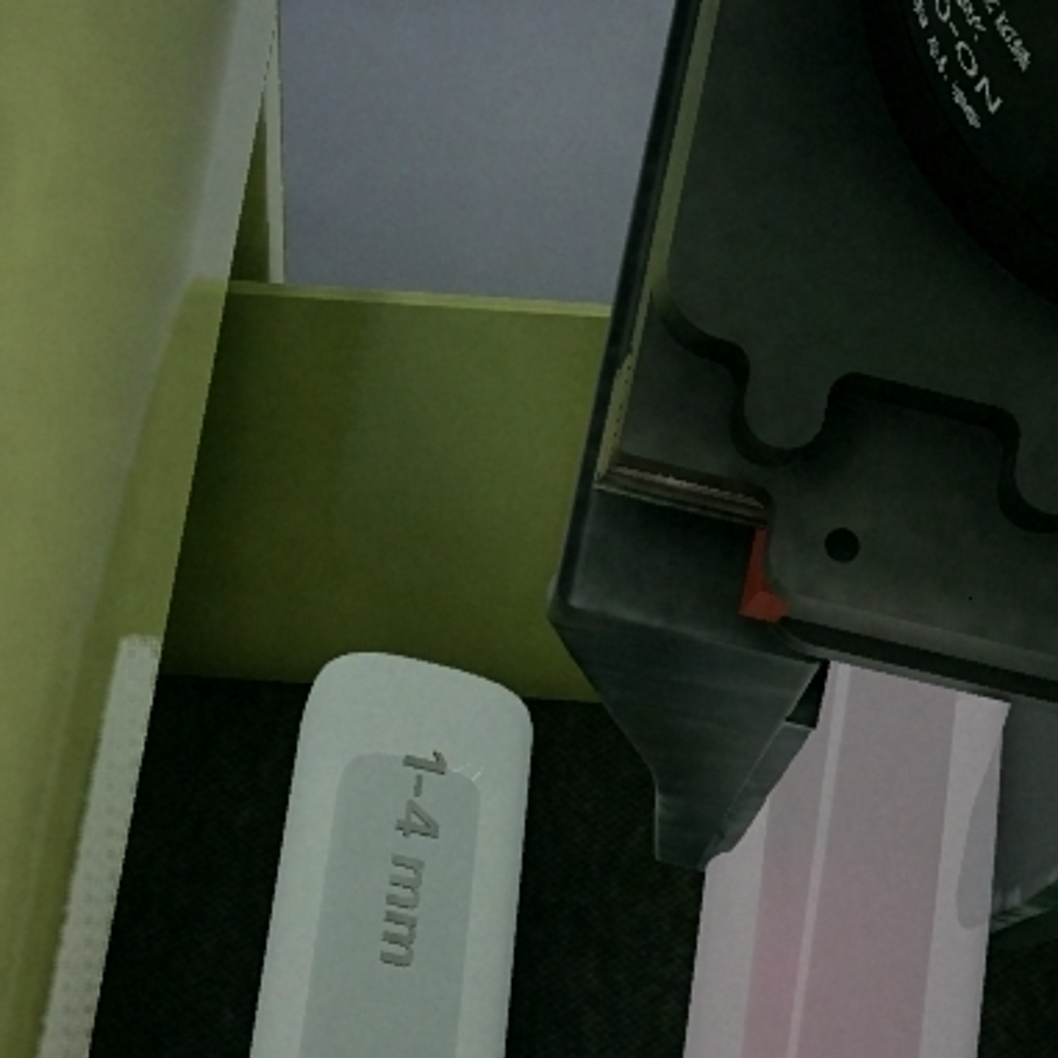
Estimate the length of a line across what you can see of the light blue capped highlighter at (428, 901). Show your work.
Actual size ≈ 2.3 cm
Opposite edges: (275, 888), (516, 909)
Size in the image = √((516 - 275)² + (909 - 888)²) = 242 px
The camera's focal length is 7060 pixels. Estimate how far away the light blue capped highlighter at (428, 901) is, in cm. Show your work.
Distance = focal length · actual size / size in the image = 7060 · 2.3 / 242 = 67.1 cm
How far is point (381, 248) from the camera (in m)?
0.924
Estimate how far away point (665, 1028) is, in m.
0.692
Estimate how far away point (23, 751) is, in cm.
57.0
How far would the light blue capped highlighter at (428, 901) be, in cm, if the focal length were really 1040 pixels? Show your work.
Distance = focal length · actual size / size in the image = 1040 · 2.3 / 242 = 9.9 cm
